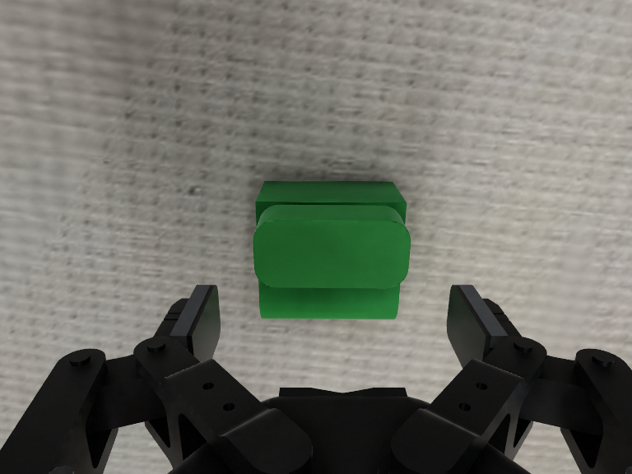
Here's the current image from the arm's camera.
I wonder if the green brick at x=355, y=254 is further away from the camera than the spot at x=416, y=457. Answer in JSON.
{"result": true}
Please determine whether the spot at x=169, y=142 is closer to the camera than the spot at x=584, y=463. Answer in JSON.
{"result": false}
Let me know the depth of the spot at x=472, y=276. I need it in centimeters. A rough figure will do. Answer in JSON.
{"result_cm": 25}
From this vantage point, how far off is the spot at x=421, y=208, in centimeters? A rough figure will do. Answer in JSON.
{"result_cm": 24}
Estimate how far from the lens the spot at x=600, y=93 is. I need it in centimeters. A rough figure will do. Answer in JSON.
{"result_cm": 21}
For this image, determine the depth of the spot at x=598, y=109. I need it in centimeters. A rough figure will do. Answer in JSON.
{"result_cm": 22}
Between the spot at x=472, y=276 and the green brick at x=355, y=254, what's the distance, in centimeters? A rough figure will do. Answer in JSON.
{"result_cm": 10}
